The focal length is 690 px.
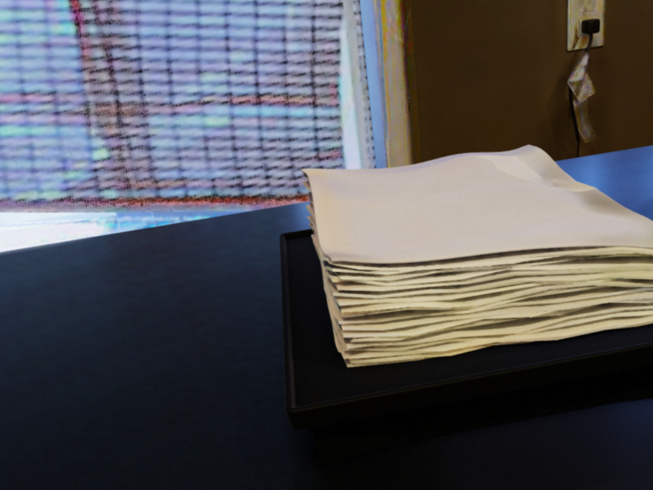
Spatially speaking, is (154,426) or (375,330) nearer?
(375,330)

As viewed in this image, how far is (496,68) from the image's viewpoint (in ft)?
4.138

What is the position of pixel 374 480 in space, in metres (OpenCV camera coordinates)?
(0.021, 0.103, 0.299)

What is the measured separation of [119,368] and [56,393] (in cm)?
3.7

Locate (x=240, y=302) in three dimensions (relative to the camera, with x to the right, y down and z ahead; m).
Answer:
(-0.060, 0.040, 0.479)

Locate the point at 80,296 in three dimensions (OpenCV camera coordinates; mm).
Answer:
(-188, 39, 523)

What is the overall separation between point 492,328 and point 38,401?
258 millimetres

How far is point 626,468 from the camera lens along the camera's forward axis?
287mm

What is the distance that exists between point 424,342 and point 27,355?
0.901ft

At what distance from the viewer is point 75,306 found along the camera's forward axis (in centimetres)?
50.6

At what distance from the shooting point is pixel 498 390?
0.978 feet

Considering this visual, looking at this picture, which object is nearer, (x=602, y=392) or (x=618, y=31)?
(x=602, y=392)

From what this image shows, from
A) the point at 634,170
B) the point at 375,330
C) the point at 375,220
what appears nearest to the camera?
the point at 375,330

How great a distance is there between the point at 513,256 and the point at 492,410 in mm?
73

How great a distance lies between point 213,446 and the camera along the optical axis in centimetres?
33.4

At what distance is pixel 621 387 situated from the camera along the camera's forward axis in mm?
323

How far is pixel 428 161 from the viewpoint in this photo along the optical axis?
46.5 cm

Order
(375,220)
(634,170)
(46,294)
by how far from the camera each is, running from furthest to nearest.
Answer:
(634,170), (46,294), (375,220)

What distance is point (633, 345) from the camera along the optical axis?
30.0cm

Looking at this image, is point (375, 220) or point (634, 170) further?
point (634, 170)

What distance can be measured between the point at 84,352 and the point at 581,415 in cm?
29.9

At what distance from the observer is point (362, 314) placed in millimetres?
306
